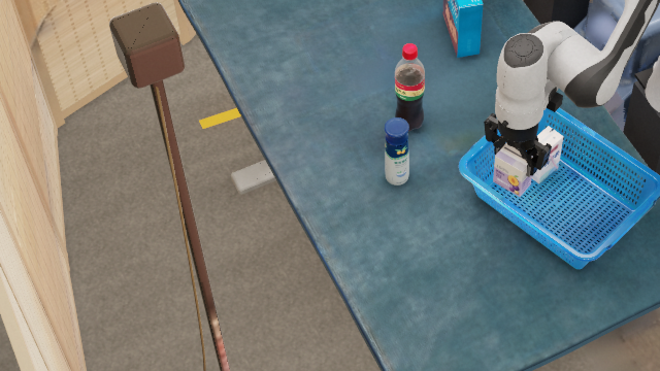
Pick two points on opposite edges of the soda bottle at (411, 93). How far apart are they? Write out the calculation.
Actual size ≈ 6.0 cm
Opposite edges: (395, 93), (423, 93)
Apparent size = 423 − 395 = 28 px
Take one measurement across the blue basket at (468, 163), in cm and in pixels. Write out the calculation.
Actual size ≈ 25.0 cm
Opposite edges: (522, 229), (595, 131)
Apparent size = √((595 − 522)² + (229 − 131)²) = 122 px
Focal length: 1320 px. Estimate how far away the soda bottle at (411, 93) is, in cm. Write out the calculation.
Distance from the camera = focal length × actual size ÷ apparent size = 1320 × 6.0 ÷ 28 = 282.9 cm
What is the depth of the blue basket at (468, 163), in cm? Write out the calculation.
Distance from the camera = focal length × actual size ÷ apparent size = 1320 × 25.0 ÷ 122 = 270.5 cm
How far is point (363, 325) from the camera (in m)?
2.597
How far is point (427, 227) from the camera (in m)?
2.724
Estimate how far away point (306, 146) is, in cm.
286.0
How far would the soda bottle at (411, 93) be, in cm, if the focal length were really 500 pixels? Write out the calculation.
Distance from the camera = focal length × actual size ÷ apparent size = 500 × 6.0 ÷ 28 = 107.1 cm
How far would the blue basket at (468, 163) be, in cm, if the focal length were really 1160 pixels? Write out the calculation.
Distance from the camera = focal length × actual size ÷ apparent size = 1160 × 25.0 ÷ 122 = 237.7 cm
